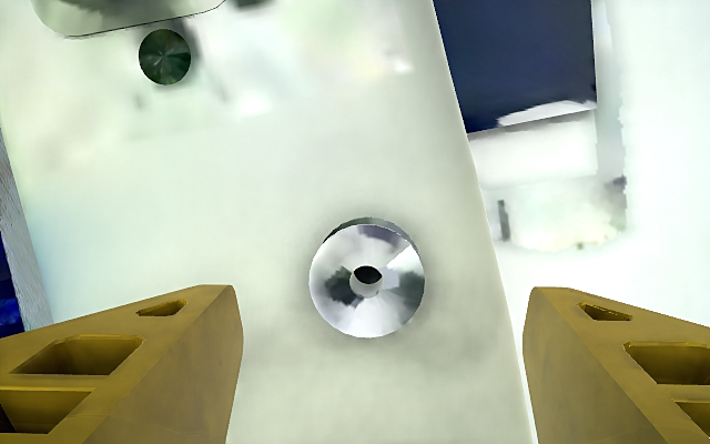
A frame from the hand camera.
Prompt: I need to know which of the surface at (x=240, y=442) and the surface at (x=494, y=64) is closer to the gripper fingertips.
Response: the surface at (x=240, y=442)

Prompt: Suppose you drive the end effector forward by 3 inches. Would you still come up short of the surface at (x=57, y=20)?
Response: no

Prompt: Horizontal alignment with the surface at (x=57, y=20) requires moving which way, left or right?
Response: left

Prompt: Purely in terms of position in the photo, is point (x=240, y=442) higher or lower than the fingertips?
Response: lower

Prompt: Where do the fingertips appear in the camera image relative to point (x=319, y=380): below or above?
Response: above

